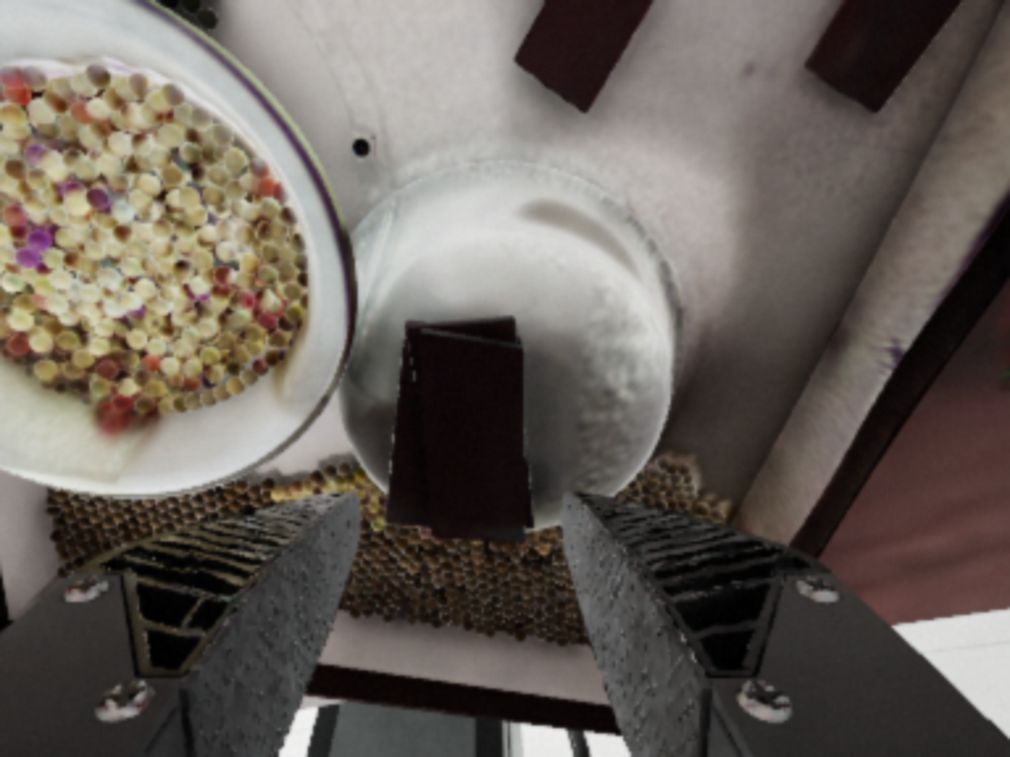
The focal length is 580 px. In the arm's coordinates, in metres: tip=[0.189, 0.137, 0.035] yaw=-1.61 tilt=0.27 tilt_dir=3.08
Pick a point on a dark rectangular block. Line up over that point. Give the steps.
Dark rectangular block: pixel (474, 498)
Spot straight below the gripper: (462, 486)
Offset right in the image ≈ 0.003 m
Offset up in the image ≈ -0.003 m
Image right, in the arm's axes = (cos(yaw), sin(yaw)) = (cos(-1.61), sin(-1.61)) = (-0.039, -0.999)
Image up, in the arm's axes = (-sin(yaw), cos(yaw)) = (0.999, -0.039)
Move = offset right × image right + offset up × image up = 0.003 × (-0.039, -0.999) + (-0.003) × (0.999, -0.039) = (-0.003, -0.003) m
Goal = tip + move = (0.189, 0.137) + (-0.003, -0.003) = (0.186, 0.134) m
Length of the move = √((-0.003)² + (-0.003)²) = 0.004 m
Already lined up (within 0.02 m)? 0.004 < 0.02, so yes
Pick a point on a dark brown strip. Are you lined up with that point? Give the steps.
Dark brown strip: pixel (590, 51)
Spot straight below the gripper: (462, 486)
Offset right in the image ≈ 0.030 m
Offset up in the image ≈ 0.092 m
Image right, in the arm's axes = (cos(yaw), sin(yaw)) = (cos(-1.61), sin(-1.61)) = (-0.039, -0.999)
Image up, in the arm's axes = (-sin(yaw), cos(yaw)) = (0.999, -0.039)
Move = offset right × image right + offset up × image up = 0.030 × (-0.039, -0.999) + 0.092 × (0.999, -0.039) = (0.091, -0.034) m
Goal = tip + move = (0.189, 0.137) + (0.091, -0.034) = (0.280, 0.103) m
Length of the move = √(0.091² + (-0.034)²) = 0.097 m
Lined up (within 0.02 m)? 0.097 ≥ 0.02, so no
